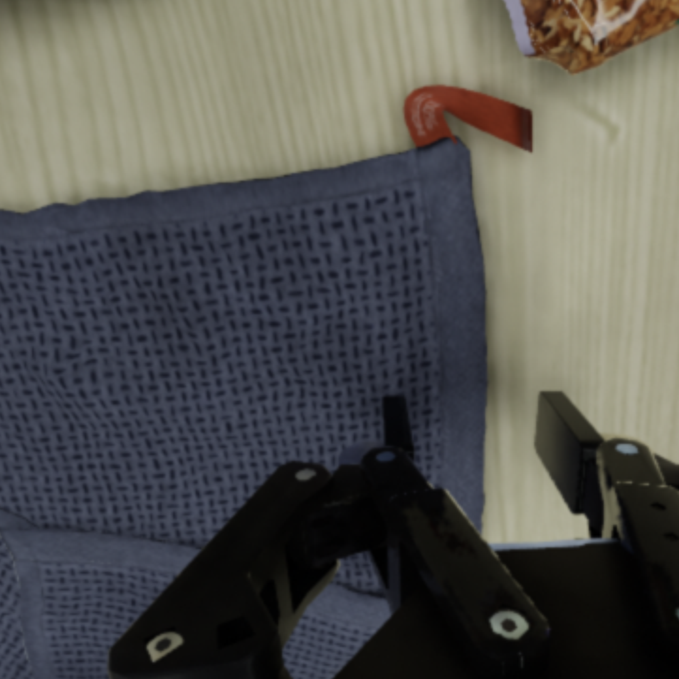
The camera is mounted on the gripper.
Is the distance from the camera to point [258, 606] smaller than the distance from the camera to point [300, 79]? True or false?
true
200 mm: is point [194, 241] farther than that from the camera? True or false?
false
distance camera point [31, 288]
(Unit: mm) Just the number.
172
How far does the camera sit from point [279, 228] in mm? Just the number.
164
Checking: how far is point [422, 81] from my camera right now in mm? Just the number.
155
How far away does point [442, 196] sit from the point where this was shot in mm? Just the number.
159
What is the Euclidean distance between point [442, 196] and point [258, 606] in mm? Just the number.
123
